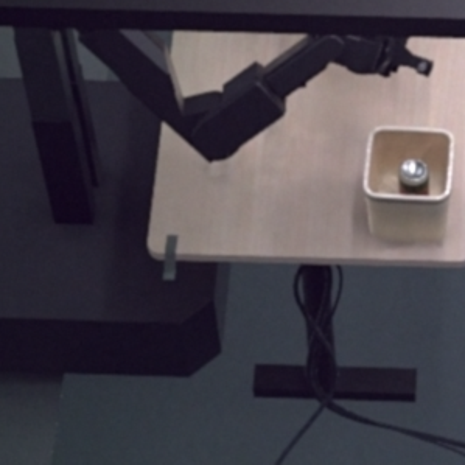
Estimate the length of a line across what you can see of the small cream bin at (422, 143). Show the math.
Real span ≈ 21.0 cm
Edges: (403, 240), (412, 127)
Apparent span = √((412 − 403)² + (240 − 127)²) = 113 px
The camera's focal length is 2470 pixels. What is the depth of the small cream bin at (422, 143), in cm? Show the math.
Distance from the camera = focal length × real span ÷ apparent span = 2470 × 21.0 ÷ 113 = 459.0 cm
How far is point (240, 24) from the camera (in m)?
3.006
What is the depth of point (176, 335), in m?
4.941
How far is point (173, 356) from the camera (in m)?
5.010
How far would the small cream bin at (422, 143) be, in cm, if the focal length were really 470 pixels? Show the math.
Distance from the camera = focal length × real span ÷ apparent span = 470 × 21.0 ÷ 113 = 87.3 cm
